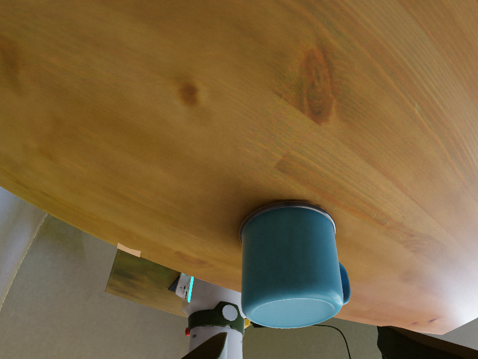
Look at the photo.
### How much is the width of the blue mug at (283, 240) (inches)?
3.1

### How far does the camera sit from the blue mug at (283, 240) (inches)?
7.8

